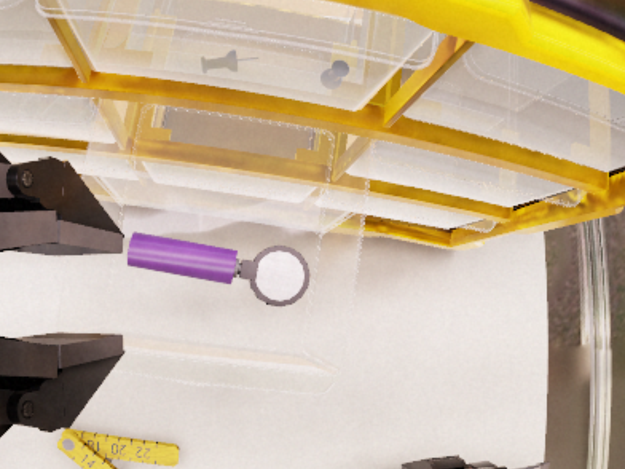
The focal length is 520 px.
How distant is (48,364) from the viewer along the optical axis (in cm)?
11.3

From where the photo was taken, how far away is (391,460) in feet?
1.332

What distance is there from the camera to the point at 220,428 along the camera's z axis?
0.385 meters

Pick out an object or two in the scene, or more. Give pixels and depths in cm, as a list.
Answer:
- ruler (82, 452): 35.1 cm
- mirror (268, 273): 27.1 cm

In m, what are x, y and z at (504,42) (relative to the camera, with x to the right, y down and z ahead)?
(0.049, -0.050, 0.121)

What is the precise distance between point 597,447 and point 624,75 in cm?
124.8

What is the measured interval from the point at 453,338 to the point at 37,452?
0.362 meters

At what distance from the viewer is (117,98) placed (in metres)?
0.199

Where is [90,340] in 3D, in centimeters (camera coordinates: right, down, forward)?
(-6.2, 2.9, 13.5)

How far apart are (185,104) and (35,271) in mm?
254

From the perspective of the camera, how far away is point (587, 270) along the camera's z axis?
1.146 metres

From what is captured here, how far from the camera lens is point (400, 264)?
0.429m

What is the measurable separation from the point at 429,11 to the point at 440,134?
0.335 ft

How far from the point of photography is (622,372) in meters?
1.158

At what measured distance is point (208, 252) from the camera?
26.3 cm
